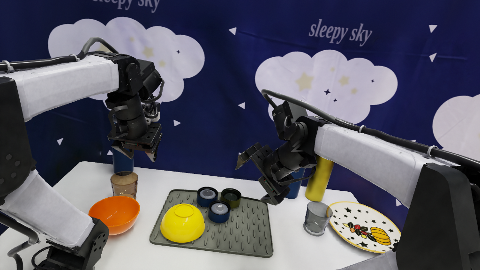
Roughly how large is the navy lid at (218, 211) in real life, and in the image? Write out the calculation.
True span ≈ 6.4 cm
Edges: (208, 211), (230, 211)
Apparent span = 230 - 208 = 22 px
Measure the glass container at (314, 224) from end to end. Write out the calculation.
True span ≈ 10.0 cm
Edges: (314, 236), (321, 202)
Apparent span = √((321 - 314)² + (236 - 202)²) = 35 px
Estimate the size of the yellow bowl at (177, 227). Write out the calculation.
True span ≈ 11.2 cm
Edges: (160, 223), (204, 223)
Apparent span = 204 - 160 = 44 px
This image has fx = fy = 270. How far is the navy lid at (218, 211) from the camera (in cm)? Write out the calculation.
Distance = focal length × true span / apparent span = 270 × 6.4 / 22 = 78.5 cm
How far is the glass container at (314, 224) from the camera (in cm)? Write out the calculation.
Distance = focal length × true span / apparent span = 270 × 10.0 / 35 = 77.1 cm
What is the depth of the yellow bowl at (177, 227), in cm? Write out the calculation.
Distance = focal length × true span / apparent span = 270 × 11.2 / 44 = 68.7 cm
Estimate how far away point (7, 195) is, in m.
0.31
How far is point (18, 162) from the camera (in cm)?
30.1
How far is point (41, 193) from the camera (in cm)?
36.4
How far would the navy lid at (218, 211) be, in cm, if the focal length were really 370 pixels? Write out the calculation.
Distance = focal length × true span / apparent span = 370 × 6.4 / 22 = 107.6 cm
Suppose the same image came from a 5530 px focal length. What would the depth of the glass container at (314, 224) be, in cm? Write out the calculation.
Distance = focal length × true span / apparent span = 5530 × 10.0 / 35 = 1580.0 cm
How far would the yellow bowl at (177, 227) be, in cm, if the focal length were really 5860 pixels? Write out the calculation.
Distance = focal length × true span / apparent span = 5860 × 11.2 / 44 = 1491.6 cm
